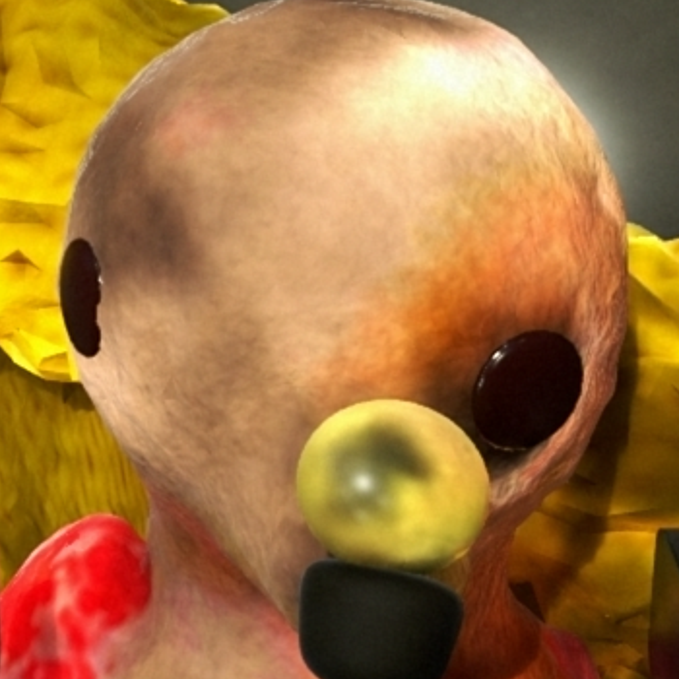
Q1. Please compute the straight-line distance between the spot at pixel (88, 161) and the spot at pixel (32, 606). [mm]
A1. 67 mm

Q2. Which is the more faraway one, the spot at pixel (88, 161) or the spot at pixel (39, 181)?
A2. The spot at pixel (39, 181)

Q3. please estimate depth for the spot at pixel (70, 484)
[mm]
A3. 283 mm

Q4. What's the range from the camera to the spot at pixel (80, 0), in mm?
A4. 260 mm

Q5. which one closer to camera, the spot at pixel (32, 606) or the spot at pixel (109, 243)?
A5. The spot at pixel (109, 243)

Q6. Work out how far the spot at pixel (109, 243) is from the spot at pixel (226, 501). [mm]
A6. 33 mm

